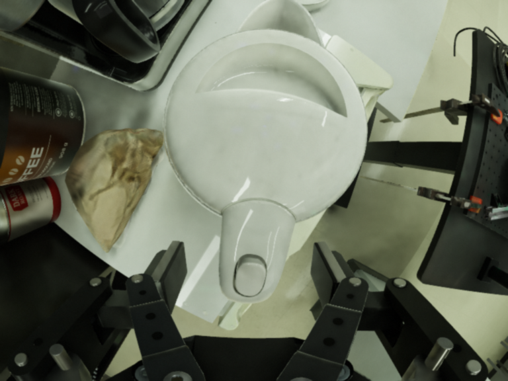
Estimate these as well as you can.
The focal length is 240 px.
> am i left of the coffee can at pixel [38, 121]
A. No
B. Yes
A
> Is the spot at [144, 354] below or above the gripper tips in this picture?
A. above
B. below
B
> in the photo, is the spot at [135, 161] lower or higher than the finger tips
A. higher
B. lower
A
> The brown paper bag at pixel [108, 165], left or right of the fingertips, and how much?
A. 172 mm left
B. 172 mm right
A
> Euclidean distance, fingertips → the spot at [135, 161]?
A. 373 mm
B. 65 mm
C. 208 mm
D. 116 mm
C
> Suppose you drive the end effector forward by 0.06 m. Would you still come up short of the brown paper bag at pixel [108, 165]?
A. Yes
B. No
A
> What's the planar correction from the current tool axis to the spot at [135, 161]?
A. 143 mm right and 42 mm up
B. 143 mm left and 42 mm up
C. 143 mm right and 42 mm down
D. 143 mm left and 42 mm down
B
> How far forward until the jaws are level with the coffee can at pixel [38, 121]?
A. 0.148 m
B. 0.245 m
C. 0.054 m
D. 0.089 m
D
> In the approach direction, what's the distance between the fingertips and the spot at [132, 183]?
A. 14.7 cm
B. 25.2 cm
A
